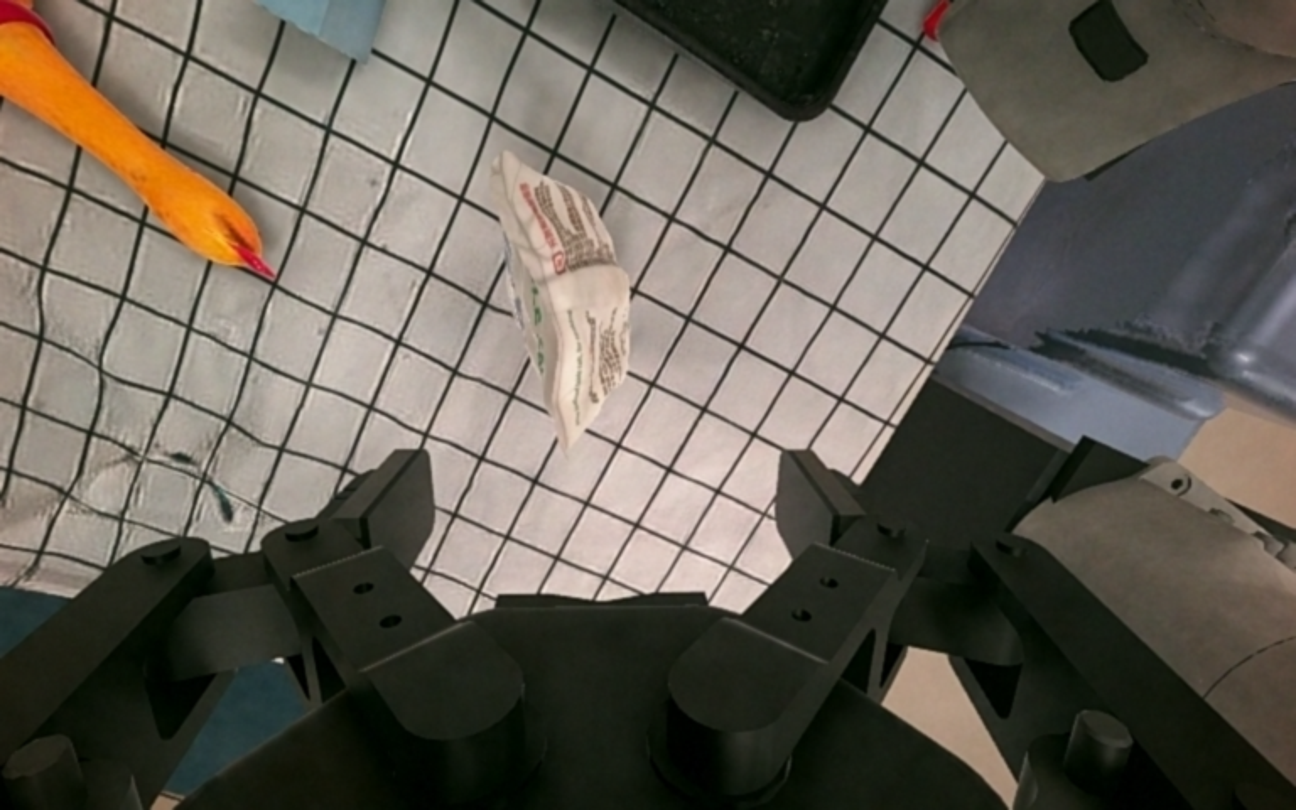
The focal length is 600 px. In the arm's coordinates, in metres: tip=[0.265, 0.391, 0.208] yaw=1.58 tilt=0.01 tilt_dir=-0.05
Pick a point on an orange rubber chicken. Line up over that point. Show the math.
Orange rubber chicken: at (48, 75)
Going straight down, the gripper lands at: (611, 356)
Error right in the picture ≈ -0.270 m
Error up in the picture ≈ 0.119 m
Picture right, in the arm's axes = (cos(yaw), sin(yaw)) = (cos(1.58), sin(1.58)) = (-0.009, 1.000)
Picture up, in the arm's axes = (-sin(yaw), cos(yaw)) = (-1.000, -0.009)
Move = error right × picture right + error up × picture up = -0.270 × (-0.009, 1.000) + 0.119 × (-1.000, -0.009) = (-0.117, -0.271) m
Goal = tip + move = (0.265, 0.391) + (-0.117, -0.271) = (0.148, 0.120) m
Distance to move = √((-0.117)² + (-0.271)²) = 0.295 m
Lined up already (within 0.02 m)? 0.295 ≥ 0.02, so no
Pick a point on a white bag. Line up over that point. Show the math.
White bag: at (552, 257)
Going straight down, the gripper lands at: (611, 356)
Error right in the picture ≈ -0.023 m
Error up in the picture ≈ 0.047 m
Picture right, in the arm's axes = (cos(yaw), sin(yaw)) = (cos(1.58), sin(1.58)) = (-0.009, 1.000)
Picture up, in the arm's axes = (-sin(yaw), cos(yaw)) = (-1.000, -0.009)
Move = error right × picture right + error up × picture up = -0.023 × (-0.009, 1.000) + 0.047 × (-1.000, -0.009) = (-0.047, -0.023) m
Goal = tip + move = (0.265, 0.391) + (-0.047, -0.023) = (0.218, 0.368) m
Distance to move = √((-0.047)² + (-0.023)²) = 0.052 m
Lined up already (within 0.02 m)? 0.052 ≥ 0.02, so no
